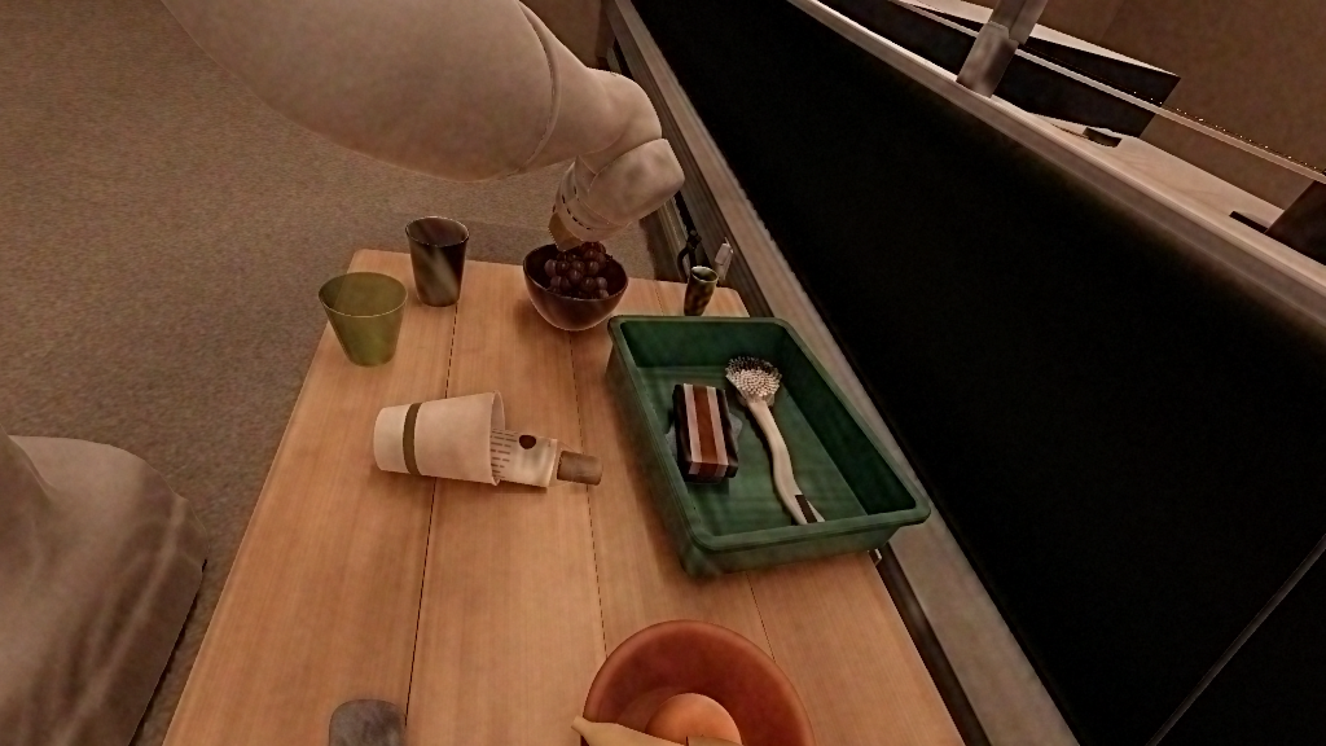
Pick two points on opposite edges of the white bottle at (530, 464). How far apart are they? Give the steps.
Physical size ≈ 4.8 cm
Edges: (527, 484), (535, 435)
Size in pixels = √((535 − 527)² + (484 − 435)²) = 50 px
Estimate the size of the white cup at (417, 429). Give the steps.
Physical size ≈ 10.8 cm
Edges: (375, 425), (489, 437)
Size in pixels = √((489 − 375)² + (437 − 425)²) = 115 px
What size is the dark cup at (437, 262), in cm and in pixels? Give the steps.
Physical size ≈ 11.7 cm
Edges: (437, 216), (437, 306)
Size in pixels = 306 − 216 = 90 px
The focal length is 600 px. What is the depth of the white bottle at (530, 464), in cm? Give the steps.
Distance from the camera = focal length × physical size ÷ size in pixels = 600 × 4.8 ÷ 50 = 57.6 cm
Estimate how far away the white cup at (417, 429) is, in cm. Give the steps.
Distance from the camera = focal length × physical size ÷ size in pixels = 600 × 10.8 ÷ 115 = 56.3 cm
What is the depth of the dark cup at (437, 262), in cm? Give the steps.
Distance from the camera = focal length × physical size ÷ size in pixels = 600 × 11.7 ÷ 90 = 78.0 cm
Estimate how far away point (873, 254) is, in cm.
97.4
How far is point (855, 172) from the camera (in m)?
1.04
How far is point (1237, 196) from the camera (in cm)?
112.5
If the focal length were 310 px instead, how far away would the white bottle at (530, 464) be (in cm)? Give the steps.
Distance from the camera = focal length × physical size ÷ size in pixels = 310 × 4.8 ÷ 50 = 29.8 cm
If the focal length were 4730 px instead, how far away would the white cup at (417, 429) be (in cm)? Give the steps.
Distance from the camera = focal length × physical size ÷ size in pixels = 4730 × 10.8 ÷ 115 = 444.2 cm
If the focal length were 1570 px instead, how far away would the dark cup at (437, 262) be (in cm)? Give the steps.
Distance from the camera = focal length × physical size ÷ size in pixels = 1570 × 11.7 ÷ 90 = 204.1 cm
